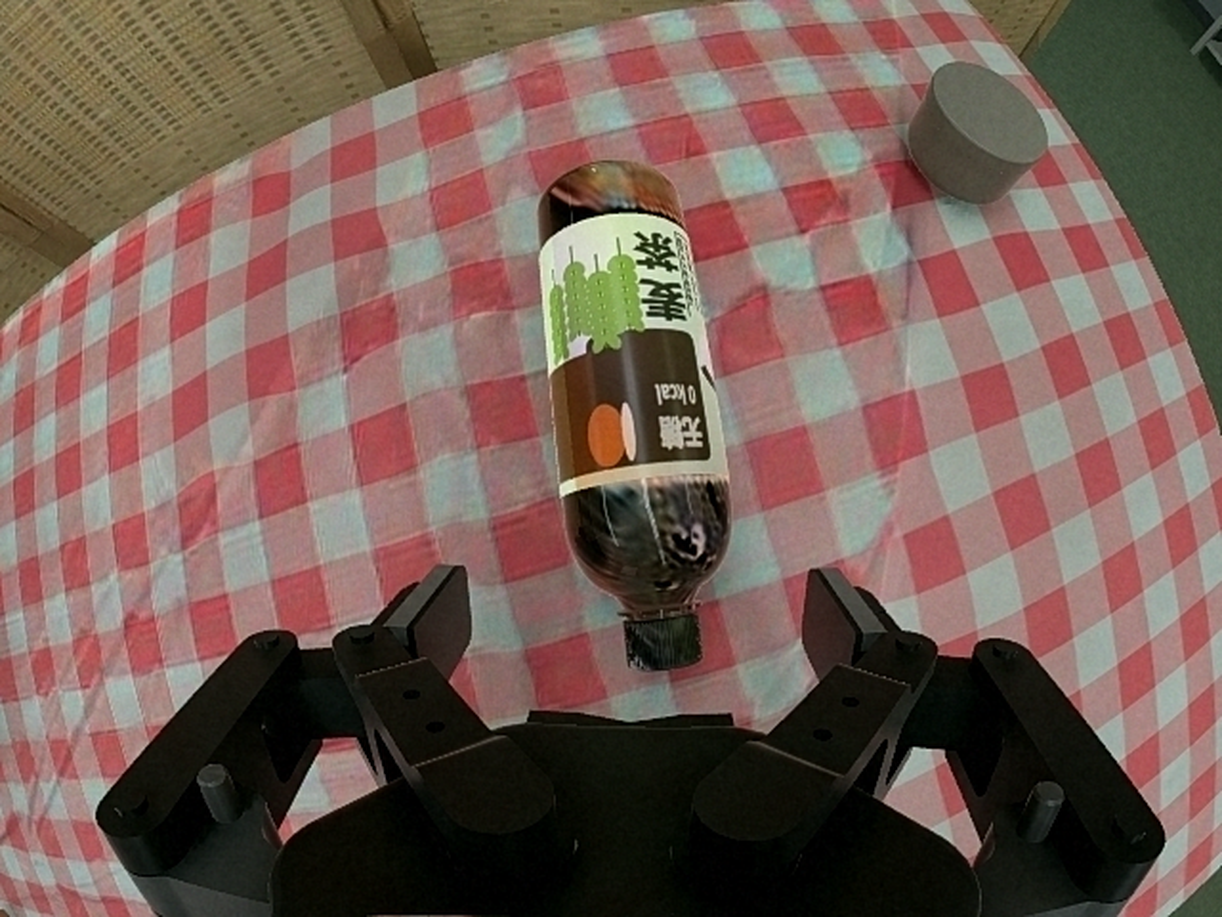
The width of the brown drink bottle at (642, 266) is 6.1 cm.
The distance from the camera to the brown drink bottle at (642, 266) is 21.3 cm.
